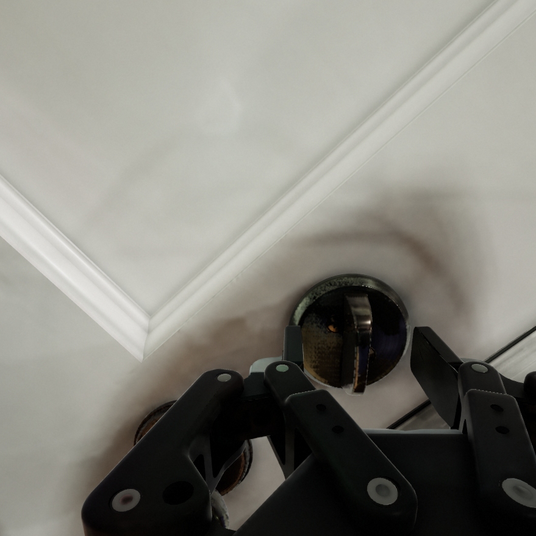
<question>Side of the surface at x=77, y=16 with respect to the end effector: left or right? Reply in plain English.</question>
<answer>From what I can see, left.</answer>
<question>from the fingertips, is the surface at x=127, y=307 under 75 mm away
Reply YES or NO.</question>
<answer>NO</answer>
<question>How far is the surface at x=77, y=16 in front of your fingers, counting only the gripper's forward direction? Reply in plain English.</question>
<answer>About 42 mm along the axis.</answer>
<question>which way in the cam pic up or down so the jaws face the surface at x=77, y=16
Reply in plain English.</question>
<answer>Shift up, then it points at the surface at x=77, y=16.</answer>
